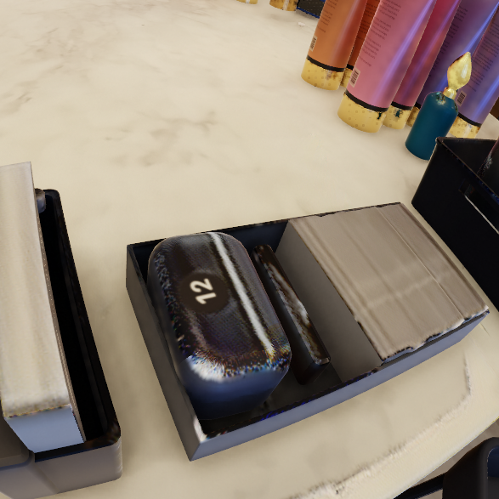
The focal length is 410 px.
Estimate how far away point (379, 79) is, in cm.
32.8
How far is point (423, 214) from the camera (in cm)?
28.7
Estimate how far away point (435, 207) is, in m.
0.274
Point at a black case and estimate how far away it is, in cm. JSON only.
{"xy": [215, 348], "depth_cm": 13.6}
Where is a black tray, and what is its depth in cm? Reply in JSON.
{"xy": [308, 403], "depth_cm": 14.2}
